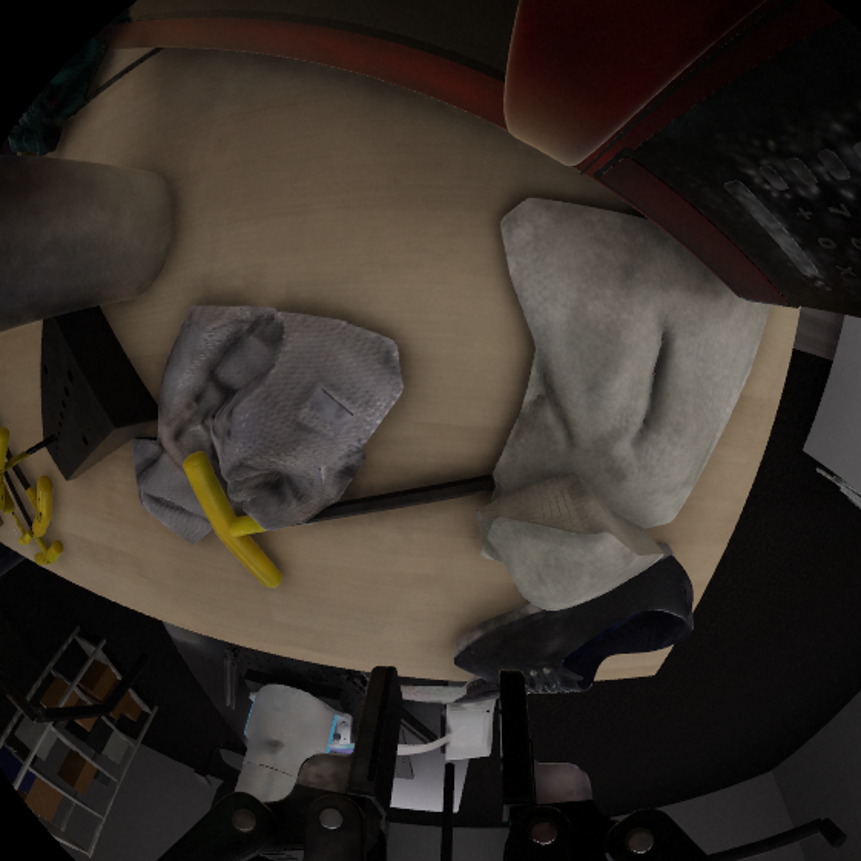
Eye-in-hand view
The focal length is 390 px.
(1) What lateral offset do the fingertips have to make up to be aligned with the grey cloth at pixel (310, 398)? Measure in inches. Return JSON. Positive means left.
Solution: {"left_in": 3.3}
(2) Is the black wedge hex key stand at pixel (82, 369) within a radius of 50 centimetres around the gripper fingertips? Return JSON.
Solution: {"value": true}
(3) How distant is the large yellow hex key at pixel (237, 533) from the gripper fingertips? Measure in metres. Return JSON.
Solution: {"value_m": 0.232}
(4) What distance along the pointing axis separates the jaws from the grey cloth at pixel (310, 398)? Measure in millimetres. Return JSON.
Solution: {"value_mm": 132}
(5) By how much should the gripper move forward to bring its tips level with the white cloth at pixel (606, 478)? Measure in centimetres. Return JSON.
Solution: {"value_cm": 13.5}
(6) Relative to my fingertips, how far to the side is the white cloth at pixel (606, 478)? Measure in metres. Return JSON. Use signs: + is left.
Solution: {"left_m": -0.082}
